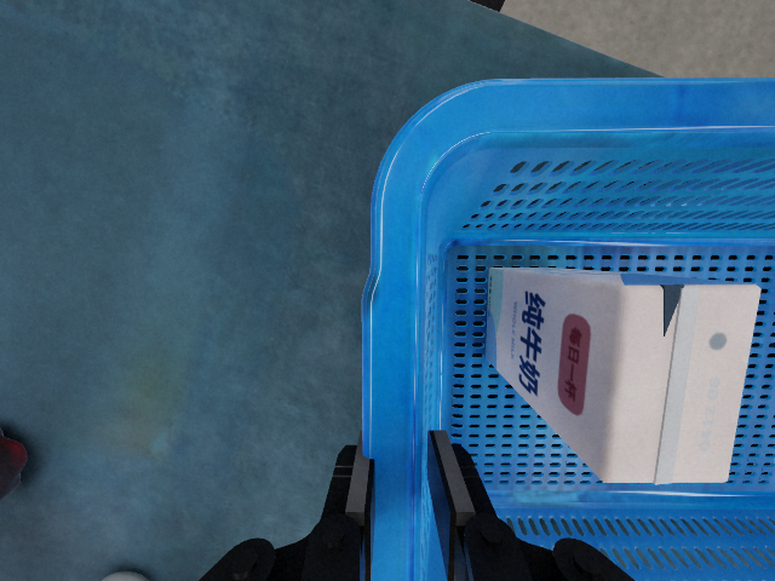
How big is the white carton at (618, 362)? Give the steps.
Real span ≈ 6.6 cm
Opposite edges: (609, 482), (625, 272)
Span in pixels = √((625 − 609)² + (482 − 272)²) = 211 px
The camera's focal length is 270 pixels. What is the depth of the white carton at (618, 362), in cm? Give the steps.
Distance = focal length × real span ÷ span in pixels = 270 × 6.6 ÷ 211 = 8.4 cm
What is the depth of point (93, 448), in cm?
20.5
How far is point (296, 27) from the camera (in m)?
0.168
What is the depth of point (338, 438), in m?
0.204
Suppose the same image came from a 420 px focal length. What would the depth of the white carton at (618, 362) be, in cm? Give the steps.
Distance = focal length × real span ÷ span in pixels = 420 × 6.6 ÷ 211 = 13.1 cm
